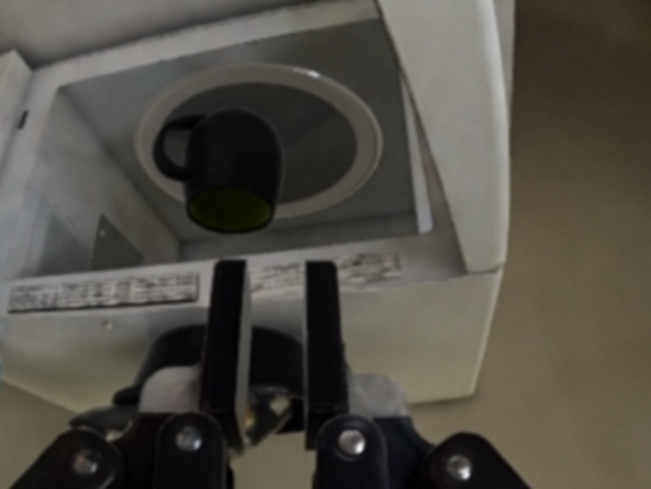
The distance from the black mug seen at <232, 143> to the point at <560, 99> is 559 millimeters.
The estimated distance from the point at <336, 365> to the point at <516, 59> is 895 millimeters.
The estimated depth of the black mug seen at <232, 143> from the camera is 526 millimeters.
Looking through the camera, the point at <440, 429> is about 653 millimeters away.
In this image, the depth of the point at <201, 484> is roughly 89 millimeters.
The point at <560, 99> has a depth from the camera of 826 millimeters.
